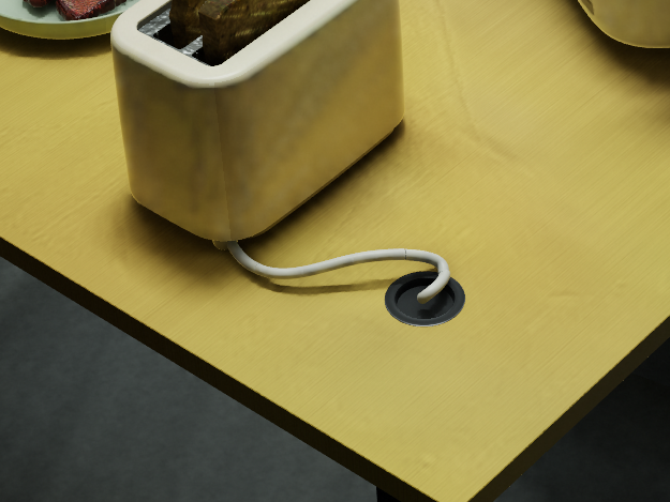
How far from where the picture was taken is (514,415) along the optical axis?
164.7 centimetres

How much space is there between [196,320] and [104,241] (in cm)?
11.9

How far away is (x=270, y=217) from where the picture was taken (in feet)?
5.860

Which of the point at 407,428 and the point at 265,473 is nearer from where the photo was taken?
the point at 407,428

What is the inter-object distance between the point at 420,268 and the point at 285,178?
0.401 feet

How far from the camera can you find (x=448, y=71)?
194.2cm

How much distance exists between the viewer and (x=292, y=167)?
5.836ft

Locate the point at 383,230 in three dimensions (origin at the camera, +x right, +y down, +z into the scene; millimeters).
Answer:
(37, -15, 1799)

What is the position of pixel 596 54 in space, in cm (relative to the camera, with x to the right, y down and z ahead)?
(21.5, -16.2, 194.8)

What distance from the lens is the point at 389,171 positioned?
6.072 feet

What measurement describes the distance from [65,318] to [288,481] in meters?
0.387

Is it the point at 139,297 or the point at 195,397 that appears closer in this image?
the point at 139,297

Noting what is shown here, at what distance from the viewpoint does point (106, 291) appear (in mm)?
1765

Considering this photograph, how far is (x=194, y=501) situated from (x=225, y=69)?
991 mm

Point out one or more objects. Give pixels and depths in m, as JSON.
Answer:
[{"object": "toaster", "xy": [223, 166], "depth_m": 1.731}]

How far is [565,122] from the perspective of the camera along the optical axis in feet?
6.182

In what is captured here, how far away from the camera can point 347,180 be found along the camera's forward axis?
1.846 meters

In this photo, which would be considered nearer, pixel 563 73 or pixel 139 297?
pixel 139 297
